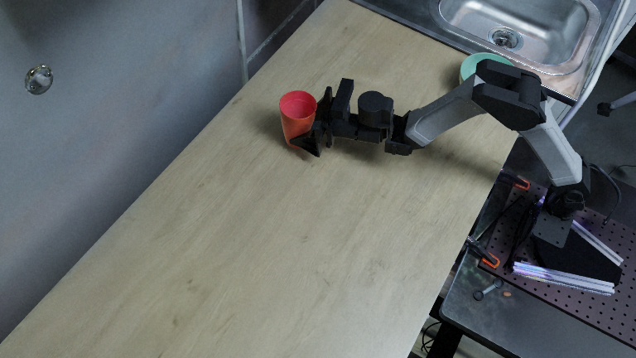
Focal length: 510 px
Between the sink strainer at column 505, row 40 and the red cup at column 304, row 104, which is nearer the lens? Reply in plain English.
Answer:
The red cup, by the look of it.
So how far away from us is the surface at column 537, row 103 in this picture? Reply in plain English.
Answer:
The depth is 89.3 cm.
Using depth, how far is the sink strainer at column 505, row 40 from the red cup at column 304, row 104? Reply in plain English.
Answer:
~87.0 cm
